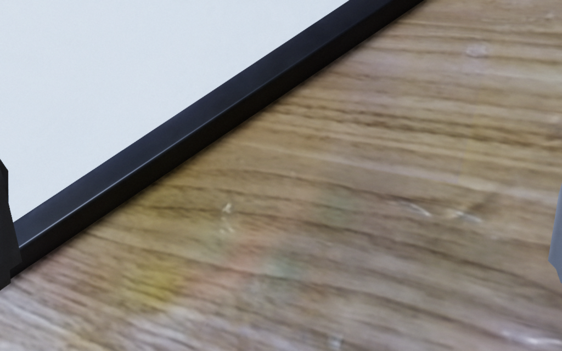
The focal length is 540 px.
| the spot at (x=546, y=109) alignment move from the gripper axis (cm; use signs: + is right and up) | [9.0, -2.1] |
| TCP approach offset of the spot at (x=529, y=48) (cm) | 13.2 |
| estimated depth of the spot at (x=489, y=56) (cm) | 20.4 |
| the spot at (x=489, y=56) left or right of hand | right |
